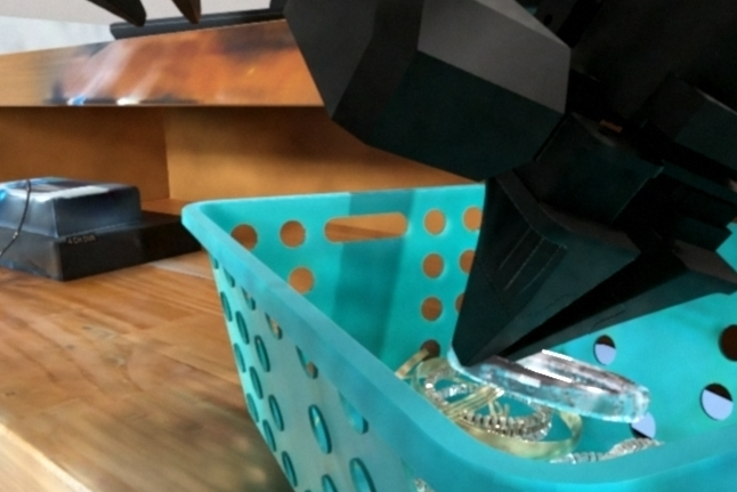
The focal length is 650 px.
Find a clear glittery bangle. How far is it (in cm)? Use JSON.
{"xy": [608, 403], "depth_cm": 19.5}
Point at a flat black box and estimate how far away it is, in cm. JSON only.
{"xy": [153, 233], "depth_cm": 70.0}
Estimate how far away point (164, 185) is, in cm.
117.2
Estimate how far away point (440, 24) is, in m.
0.107
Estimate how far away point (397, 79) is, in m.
0.107
